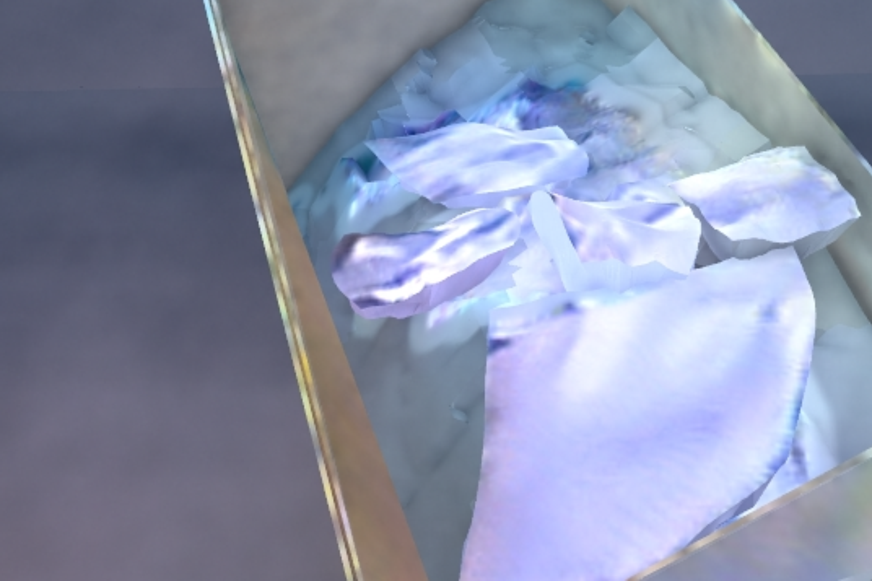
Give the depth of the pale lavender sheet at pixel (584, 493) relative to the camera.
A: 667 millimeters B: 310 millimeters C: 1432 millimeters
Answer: A
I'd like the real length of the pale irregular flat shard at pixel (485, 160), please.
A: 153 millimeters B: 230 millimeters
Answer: A
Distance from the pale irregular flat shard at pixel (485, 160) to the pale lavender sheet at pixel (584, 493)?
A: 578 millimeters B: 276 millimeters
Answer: B
